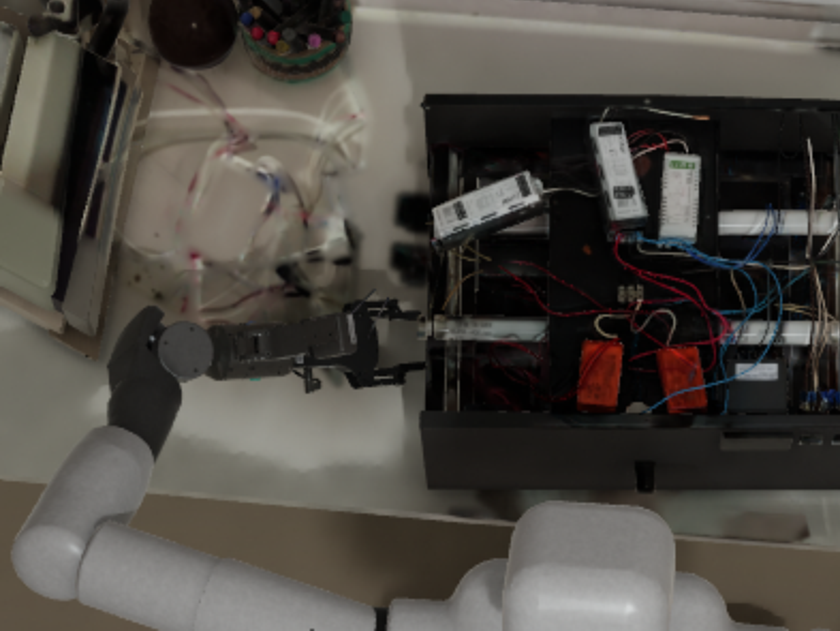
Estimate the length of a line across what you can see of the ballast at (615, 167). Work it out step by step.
Real size ≈ 11.2 cm
Edge pixels: (606, 122), (629, 228)
Size in pixels = sqrt((629 - 606)^2 + (228 - 122)^2) = 108 px
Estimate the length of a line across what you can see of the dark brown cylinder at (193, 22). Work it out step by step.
Real size ≈ 9.5 cm
Edge pixels: (149, 11), (236, 33)
Size in pixels = sqrt((236 - 149)^2 + (33 - 11)^2) = 90 px
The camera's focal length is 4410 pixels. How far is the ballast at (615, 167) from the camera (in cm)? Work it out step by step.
Depth = focal length * real size / size in pixels = 4410 * 11.2 / 108 = 457.3 cm
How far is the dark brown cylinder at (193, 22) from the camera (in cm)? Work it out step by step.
Depth = focal length * real size / size in pixels = 4410 * 9.5 / 90 = 465.5 cm
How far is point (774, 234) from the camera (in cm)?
447.5
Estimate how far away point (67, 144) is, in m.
4.593
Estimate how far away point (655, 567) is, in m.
3.941
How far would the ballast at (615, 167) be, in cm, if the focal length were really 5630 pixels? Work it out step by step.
Depth = focal length * real size / size in pixels = 5630 * 11.2 / 108 = 583.9 cm
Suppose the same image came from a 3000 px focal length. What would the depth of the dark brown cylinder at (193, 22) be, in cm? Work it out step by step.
Depth = focal length * real size / size in pixels = 3000 * 9.5 / 90 = 316.7 cm
